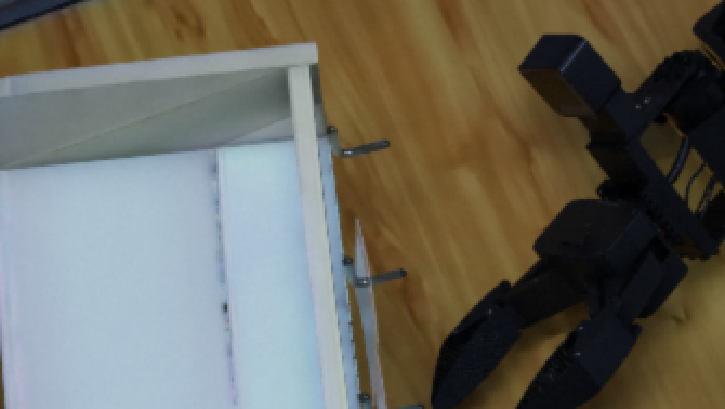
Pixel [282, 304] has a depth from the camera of 1.9 m.
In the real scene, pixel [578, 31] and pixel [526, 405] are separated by 0.4 m, point to point.
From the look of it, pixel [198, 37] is 2.3 m from the camera.
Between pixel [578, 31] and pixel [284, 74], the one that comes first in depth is pixel [284, 74].
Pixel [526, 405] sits 2.0 m from the camera.
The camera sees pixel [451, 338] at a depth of 2.1 m.
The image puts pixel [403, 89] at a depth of 2.3 m.
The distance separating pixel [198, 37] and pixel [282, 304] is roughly 0.4 m.
